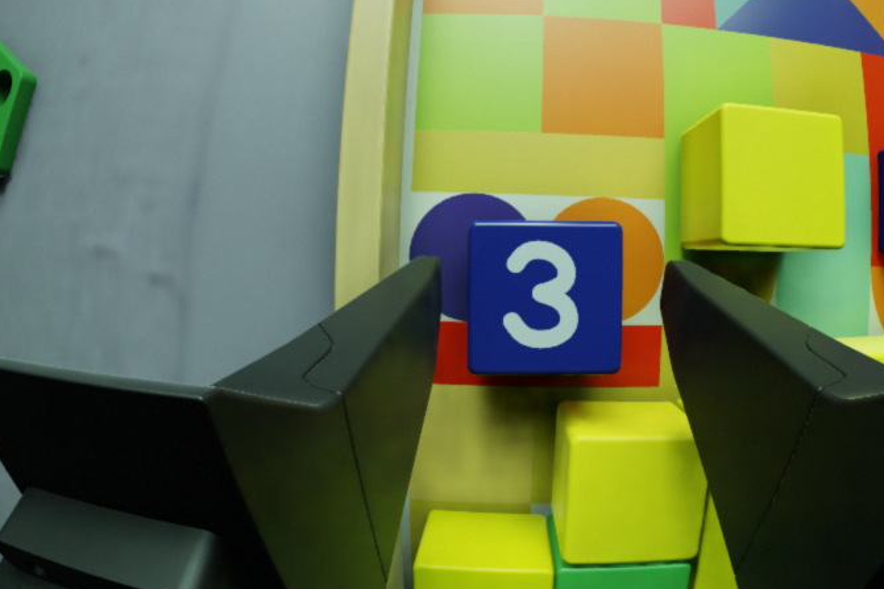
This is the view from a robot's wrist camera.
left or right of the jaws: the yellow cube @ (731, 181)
right
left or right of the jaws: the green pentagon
left
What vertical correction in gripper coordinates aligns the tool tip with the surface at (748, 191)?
up by 1.6 cm
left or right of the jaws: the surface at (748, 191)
right
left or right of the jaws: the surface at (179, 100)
left
